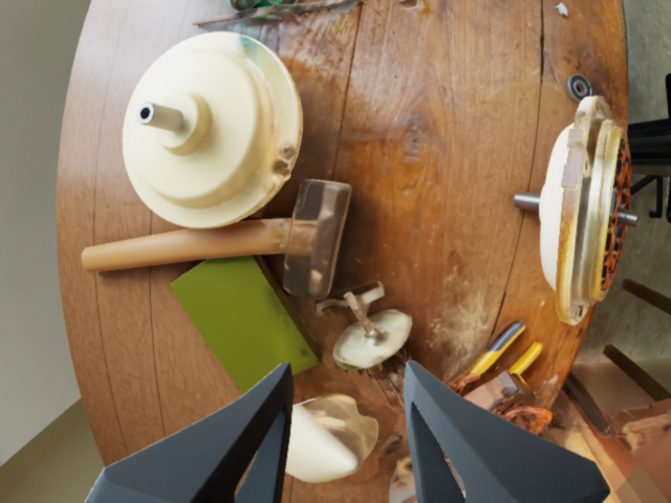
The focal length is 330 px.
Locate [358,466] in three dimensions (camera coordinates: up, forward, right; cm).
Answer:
(-19.8, 26.0, 2.1)

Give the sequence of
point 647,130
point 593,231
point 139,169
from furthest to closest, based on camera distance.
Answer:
point 647,130 > point 139,169 > point 593,231

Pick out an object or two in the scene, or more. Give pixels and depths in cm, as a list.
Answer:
- cream pointed cone (320,451): 28.0 cm
- sledgehammer (318,235): 27.0 cm
- cream fan housing (185,114): 21.7 cm
- fan motor stator (586,235): 17.2 cm
- green box (247,342): 32.8 cm

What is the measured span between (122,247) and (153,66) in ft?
0.645

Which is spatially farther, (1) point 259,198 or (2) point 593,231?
(1) point 259,198

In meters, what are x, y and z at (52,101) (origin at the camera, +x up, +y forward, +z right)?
(0.776, 1.144, -1.458)

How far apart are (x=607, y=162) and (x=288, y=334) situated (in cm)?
31.1

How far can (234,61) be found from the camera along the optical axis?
0.223 m

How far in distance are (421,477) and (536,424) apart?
0.251m

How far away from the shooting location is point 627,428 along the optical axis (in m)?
0.268

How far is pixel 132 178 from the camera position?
271mm

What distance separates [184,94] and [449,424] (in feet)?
0.848

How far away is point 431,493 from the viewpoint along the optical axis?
0.246ft

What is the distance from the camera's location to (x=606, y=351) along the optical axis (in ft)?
3.611

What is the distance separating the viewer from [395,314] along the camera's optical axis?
30.9cm

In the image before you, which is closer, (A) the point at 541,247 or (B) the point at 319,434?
(A) the point at 541,247

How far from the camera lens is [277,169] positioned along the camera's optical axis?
256 millimetres

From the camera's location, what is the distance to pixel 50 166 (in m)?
1.216
